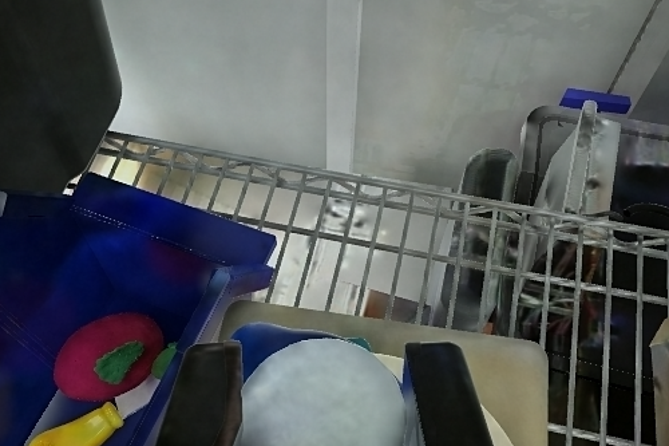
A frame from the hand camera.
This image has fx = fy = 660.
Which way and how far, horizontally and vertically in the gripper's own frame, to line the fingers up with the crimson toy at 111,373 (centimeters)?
It's 10.9 centimeters left and 14.7 centimeters down.
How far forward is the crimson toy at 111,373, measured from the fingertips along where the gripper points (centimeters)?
21.7 centimeters.
